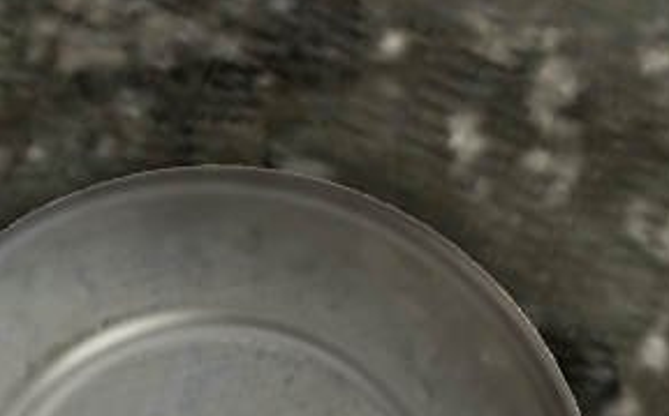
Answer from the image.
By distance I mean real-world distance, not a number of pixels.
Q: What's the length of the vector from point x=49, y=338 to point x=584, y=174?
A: 0.072 metres
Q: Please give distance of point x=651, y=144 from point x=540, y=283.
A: 0.023 metres
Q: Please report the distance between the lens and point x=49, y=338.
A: 0.140 metres
